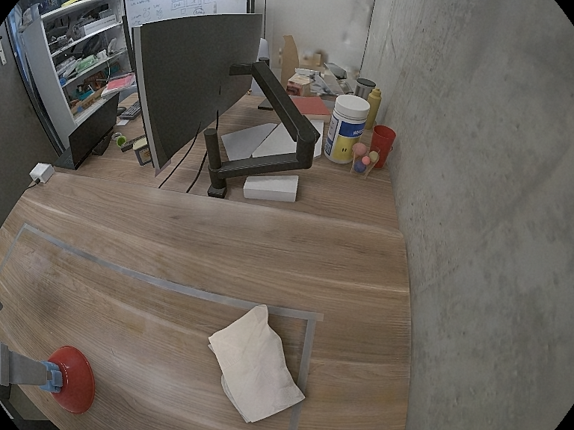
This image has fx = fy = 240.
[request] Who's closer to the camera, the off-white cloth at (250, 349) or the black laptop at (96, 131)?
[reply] off-white cloth
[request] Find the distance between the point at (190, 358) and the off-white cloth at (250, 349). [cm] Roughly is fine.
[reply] 13
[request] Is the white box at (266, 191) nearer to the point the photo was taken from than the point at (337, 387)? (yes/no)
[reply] No
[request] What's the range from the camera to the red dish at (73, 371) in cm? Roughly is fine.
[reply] 26
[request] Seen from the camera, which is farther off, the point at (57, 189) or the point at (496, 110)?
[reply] point at (57, 189)
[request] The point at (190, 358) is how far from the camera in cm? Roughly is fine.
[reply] 37
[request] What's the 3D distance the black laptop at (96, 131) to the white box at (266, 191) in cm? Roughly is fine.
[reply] 84
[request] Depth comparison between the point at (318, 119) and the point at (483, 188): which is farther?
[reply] point at (318, 119)
